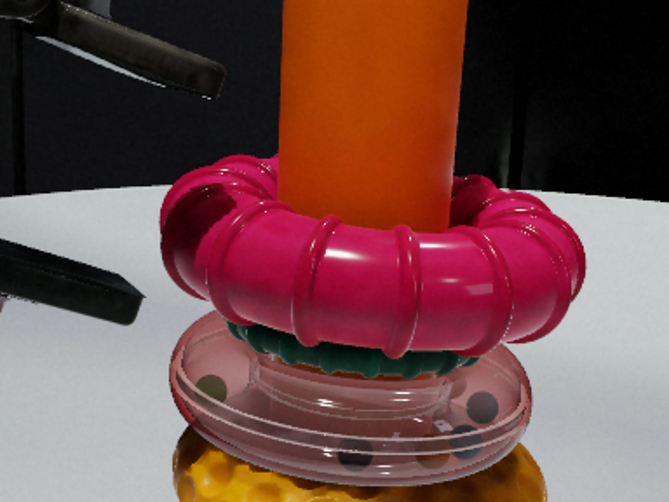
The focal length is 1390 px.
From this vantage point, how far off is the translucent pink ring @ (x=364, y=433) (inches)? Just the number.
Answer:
11
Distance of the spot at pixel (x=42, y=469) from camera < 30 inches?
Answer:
Yes.
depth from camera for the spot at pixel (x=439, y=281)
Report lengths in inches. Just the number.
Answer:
11
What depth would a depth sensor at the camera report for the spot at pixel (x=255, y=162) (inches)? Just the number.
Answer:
13
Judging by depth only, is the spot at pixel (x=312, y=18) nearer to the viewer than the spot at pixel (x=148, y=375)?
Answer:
Yes.
